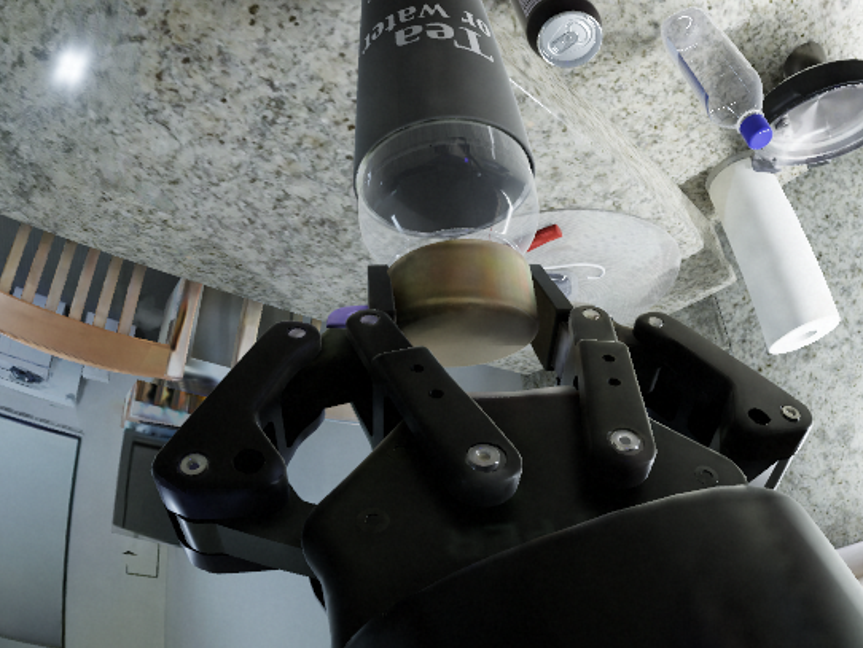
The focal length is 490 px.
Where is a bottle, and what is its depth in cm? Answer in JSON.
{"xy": [406, 187], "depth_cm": 15.2}
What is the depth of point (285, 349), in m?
0.11
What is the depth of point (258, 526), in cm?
7.1
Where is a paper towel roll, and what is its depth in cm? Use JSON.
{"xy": [792, 276], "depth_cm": 48.1}
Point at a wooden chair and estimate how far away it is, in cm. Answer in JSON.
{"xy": [70, 343], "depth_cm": 68.2}
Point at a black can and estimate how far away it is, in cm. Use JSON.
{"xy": [559, 0], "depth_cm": 32.2}
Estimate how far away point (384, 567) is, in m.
0.06
